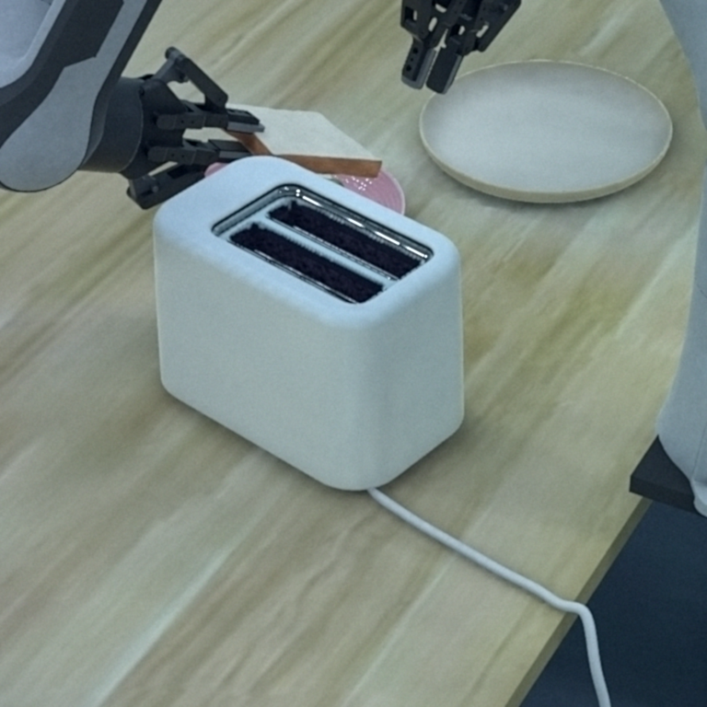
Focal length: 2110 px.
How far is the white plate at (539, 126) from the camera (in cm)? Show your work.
Real span ≈ 22.6 cm
Opposite edges: (419, 131), (671, 131)
Span in the image = 671 - 419 = 252 px
Depth = focal length * real span / span in the image = 2110 * 22.6 / 252 = 189.2 cm
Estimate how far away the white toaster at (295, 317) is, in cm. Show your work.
Real span ≈ 25.1 cm
Opposite edges: (153, 249), (463, 397)
Span in the image = sqrt((463 - 153)^2 + (397 - 249)^2) = 344 px
Depth = focal length * real span / span in the image = 2110 * 25.1 / 344 = 154.0 cm
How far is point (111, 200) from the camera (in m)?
1.843
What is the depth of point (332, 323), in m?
1.439
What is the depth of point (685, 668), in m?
2.398
